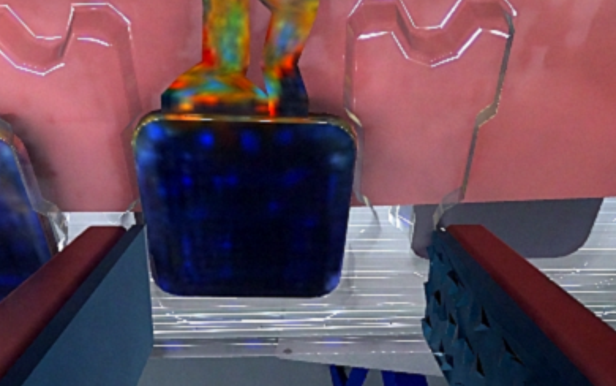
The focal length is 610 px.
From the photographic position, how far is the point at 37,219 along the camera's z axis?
0.100m

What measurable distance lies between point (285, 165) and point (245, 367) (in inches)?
53.44

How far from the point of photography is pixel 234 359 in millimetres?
1366

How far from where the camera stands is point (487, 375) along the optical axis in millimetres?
68

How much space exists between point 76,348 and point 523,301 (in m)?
0.046

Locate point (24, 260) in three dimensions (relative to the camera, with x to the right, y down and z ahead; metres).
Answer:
(-0.050, 0.012, 0.105)

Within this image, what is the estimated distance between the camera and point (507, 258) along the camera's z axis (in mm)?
79

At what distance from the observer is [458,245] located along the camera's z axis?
86 mm

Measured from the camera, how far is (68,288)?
0.220ft

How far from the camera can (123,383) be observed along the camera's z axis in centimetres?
7.7

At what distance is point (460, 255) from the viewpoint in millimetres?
82

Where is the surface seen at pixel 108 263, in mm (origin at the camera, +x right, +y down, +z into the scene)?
(-25, 9, 74)

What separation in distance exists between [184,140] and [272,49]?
0.064ft

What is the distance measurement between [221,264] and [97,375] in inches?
1.71

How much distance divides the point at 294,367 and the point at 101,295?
137.8 cm

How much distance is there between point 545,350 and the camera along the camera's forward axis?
0.181 ft

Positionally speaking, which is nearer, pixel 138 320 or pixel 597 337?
pixel 597 337

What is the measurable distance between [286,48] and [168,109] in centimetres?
2.0

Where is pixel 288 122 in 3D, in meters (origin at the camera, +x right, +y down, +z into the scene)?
(-0.003, -0.010, 0.091)
